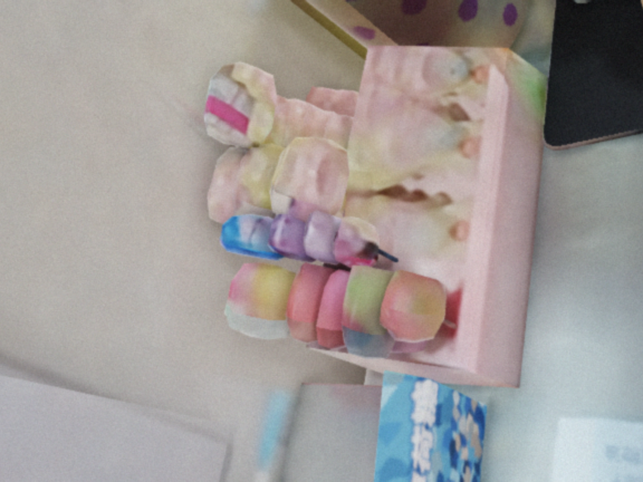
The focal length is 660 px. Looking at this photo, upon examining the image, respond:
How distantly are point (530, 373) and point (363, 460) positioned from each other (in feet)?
0.405

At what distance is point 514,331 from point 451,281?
0.177 ft

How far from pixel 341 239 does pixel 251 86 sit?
0.134m

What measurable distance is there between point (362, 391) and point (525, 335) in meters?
0.117

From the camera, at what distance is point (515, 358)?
417 mm

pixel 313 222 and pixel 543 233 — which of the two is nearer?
pixel 313 222

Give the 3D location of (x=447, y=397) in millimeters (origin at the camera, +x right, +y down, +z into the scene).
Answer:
(76, 94, 393)

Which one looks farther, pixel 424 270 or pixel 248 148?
pixel 248 148

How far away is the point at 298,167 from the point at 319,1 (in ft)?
0.485

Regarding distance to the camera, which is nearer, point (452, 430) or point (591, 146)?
point (452, 430)

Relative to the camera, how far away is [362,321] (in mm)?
378

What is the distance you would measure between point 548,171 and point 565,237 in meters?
0.055

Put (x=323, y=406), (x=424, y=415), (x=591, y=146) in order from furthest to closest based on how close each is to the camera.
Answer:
(x=323, y=406), (x=591, y=146), (x=424, y=415)

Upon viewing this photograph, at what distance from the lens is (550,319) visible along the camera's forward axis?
416 mm

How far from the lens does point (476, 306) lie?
0.404 m

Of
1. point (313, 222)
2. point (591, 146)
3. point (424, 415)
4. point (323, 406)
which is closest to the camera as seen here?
point (424, 415)

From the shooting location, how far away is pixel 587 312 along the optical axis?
400mm

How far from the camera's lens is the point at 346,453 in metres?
0.447

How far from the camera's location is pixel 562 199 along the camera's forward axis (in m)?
0.442

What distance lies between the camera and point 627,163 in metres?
0.416

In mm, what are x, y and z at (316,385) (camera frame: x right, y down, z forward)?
(-4, 108, 492)

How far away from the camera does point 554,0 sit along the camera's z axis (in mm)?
512

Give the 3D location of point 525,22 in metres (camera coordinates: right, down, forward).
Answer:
(0.165, -0.177, 0.527)
